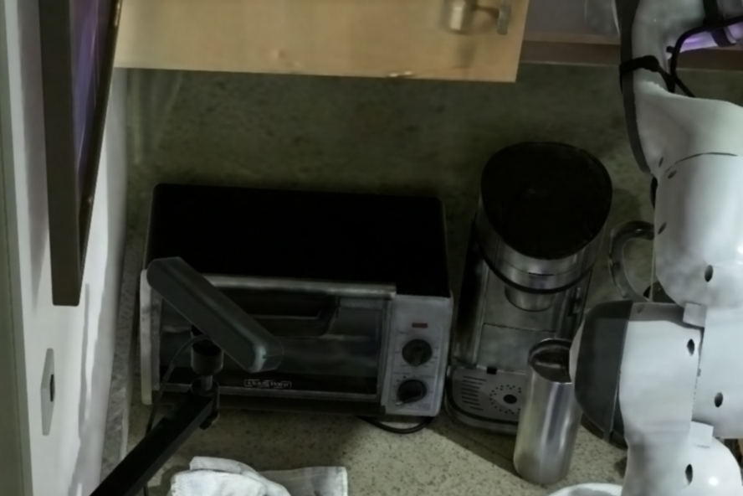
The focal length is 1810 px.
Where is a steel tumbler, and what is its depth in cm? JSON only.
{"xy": [548, 377], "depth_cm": 227.8}
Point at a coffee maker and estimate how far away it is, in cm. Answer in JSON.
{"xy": [514, 223], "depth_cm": 219.7}
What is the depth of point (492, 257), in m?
2.223
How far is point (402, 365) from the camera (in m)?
2.291
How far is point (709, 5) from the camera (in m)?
1.662
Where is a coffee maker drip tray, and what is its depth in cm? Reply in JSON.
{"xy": [518, 380], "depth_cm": 242.3}
